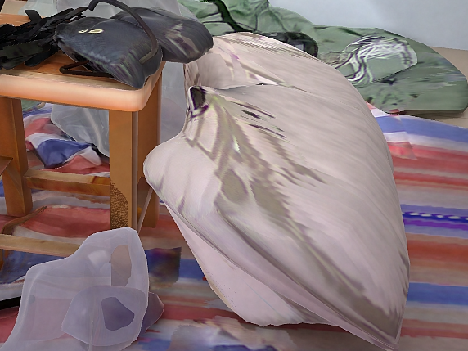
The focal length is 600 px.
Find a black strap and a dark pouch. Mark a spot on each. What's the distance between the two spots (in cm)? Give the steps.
Black strap: at (11, 302), depth ≈ 93.2 cm
Dark pouch: at (96, 46), depth ≈ 77.7 cm
Gap across the image ≈ 41.2 cm
Depth gap = 93.2 − 77.7 = 15.5 cm
Total distance = √(gap across the image² + depth gap²) = √(41.2² + 15.5²) = 44.0 cm
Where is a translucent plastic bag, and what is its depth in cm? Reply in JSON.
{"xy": [75, 292], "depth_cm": 77.1}
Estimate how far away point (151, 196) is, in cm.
108.3
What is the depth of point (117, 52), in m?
0.764
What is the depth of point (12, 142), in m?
1.052
